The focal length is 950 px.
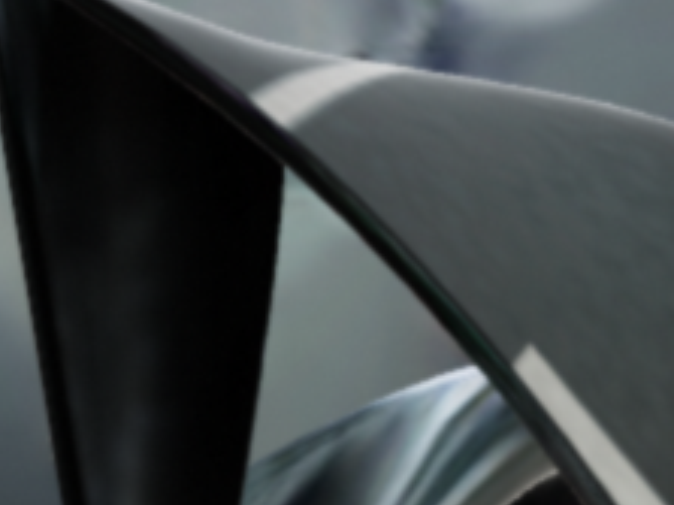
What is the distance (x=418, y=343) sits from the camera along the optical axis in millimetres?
263

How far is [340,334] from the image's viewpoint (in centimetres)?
26.2

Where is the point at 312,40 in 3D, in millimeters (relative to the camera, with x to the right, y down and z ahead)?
(-8, -55, 265)

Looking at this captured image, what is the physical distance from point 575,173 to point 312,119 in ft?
0.098

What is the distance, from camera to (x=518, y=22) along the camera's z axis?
0.880ft

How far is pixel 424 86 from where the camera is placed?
109 mm

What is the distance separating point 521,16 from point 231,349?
6.33 inches

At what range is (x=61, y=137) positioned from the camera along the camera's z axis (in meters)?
0.094

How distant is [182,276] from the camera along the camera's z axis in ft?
0.422

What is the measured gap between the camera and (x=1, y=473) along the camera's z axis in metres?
0.253

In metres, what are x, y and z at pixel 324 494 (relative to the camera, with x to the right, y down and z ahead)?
(-0.002, 0.040, 0.159)

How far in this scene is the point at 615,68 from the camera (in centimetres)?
26.9

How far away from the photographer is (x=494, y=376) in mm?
91

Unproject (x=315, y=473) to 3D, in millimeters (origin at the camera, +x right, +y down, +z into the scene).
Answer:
(-4, 37, 158)
